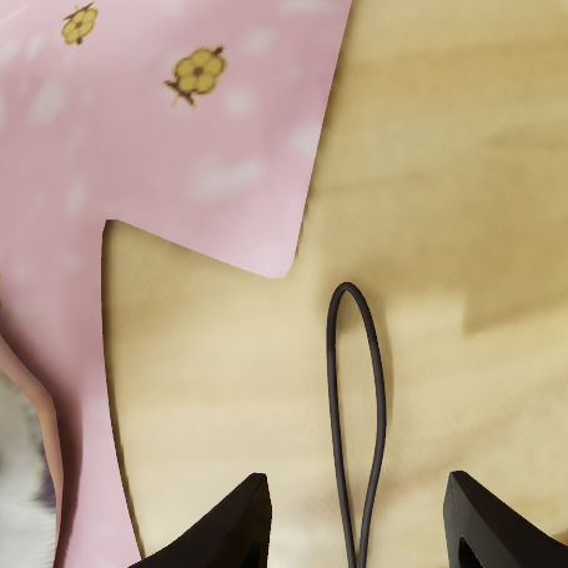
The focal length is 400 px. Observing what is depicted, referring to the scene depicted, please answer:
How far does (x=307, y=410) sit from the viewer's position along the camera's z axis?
123 mm

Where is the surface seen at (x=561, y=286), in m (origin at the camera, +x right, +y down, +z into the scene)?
(0.089, 0.004, 0.110)

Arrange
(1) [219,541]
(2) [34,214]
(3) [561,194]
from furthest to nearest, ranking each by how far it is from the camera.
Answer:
(2) [34,214]
(3) [561,194]
(1) [219,541]

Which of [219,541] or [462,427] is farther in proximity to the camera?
[462,427]

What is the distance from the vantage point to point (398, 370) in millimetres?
118

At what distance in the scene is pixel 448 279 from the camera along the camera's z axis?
0.116 meters

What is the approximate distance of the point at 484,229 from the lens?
115 millimetres

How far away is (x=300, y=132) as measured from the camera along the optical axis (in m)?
0.120

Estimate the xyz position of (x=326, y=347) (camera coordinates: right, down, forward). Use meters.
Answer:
(0.012, 0.019, 0.119)

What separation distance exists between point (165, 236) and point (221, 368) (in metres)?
0.046

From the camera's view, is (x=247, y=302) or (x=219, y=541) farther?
(x=247, y=302)

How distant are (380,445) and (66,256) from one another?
120 mm

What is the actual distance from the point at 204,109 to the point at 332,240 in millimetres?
61

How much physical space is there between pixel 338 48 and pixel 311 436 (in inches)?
5.06

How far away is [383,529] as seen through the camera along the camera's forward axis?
0.118m

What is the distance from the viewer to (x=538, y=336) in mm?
111

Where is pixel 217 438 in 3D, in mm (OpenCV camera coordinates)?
(-23, 51, 127)

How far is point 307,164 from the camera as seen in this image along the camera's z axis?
120 mm

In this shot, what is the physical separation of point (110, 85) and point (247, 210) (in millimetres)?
76

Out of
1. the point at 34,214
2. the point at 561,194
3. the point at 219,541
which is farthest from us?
the point at 34,214

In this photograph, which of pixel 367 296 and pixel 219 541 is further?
pixel 367 296

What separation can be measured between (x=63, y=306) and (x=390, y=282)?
4.41 inches

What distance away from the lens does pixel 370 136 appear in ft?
0.397
